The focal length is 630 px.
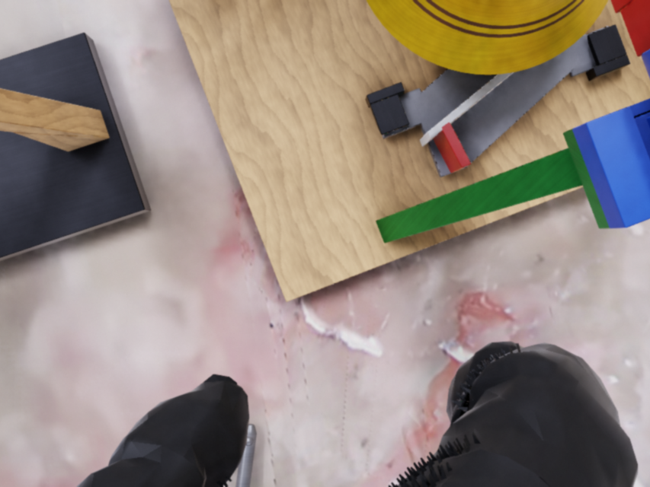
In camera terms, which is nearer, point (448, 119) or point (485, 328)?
point (448, 119)

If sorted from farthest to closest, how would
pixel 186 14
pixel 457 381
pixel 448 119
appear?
pixel 186 14 > pixel 448 119 > pixel 457 381

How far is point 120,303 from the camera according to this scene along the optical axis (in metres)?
0.27

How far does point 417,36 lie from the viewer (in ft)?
0.69

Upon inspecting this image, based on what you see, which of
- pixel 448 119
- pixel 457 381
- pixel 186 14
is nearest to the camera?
pixel 457 381

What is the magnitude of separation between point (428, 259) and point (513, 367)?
0.610 feet

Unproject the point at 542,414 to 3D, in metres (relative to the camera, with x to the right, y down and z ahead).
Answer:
(0.026, 0.021, 0.076)

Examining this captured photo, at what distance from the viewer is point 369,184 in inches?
10.18

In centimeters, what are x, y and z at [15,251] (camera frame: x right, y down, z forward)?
(-12.5, 0.3, 25.9)

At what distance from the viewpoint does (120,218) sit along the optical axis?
262 millimetres

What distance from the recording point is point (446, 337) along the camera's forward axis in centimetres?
27.2

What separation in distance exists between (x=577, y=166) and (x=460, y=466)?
10.2cm

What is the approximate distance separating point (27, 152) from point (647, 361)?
0.28 meters

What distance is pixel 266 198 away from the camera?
258mm

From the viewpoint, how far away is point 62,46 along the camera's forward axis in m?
0.26

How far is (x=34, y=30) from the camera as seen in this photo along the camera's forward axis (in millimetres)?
269

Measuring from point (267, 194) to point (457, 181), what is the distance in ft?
0.26

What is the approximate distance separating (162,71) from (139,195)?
5.5 centimetres

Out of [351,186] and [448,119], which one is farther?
[351,186]

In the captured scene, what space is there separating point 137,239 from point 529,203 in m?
0.17

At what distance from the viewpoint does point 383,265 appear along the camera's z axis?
27.1 centimetres

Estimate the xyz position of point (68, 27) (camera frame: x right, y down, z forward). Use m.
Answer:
(-0.109, -0.092, 0.270)
